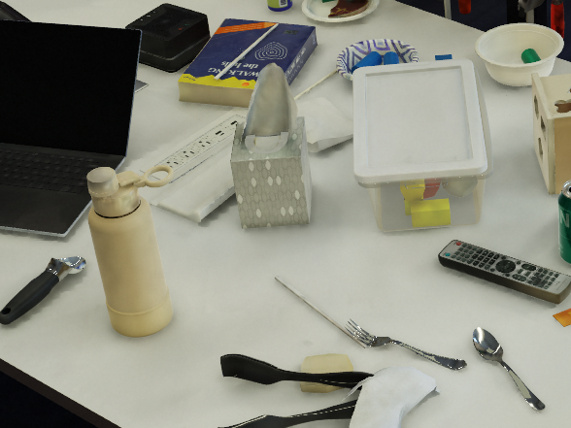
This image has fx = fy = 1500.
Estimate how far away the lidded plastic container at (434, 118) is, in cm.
233.9
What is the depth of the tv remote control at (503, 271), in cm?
227.2
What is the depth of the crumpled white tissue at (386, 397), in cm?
207.7
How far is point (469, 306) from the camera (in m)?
2.141
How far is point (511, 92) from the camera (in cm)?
262.1
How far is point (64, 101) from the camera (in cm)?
261.1
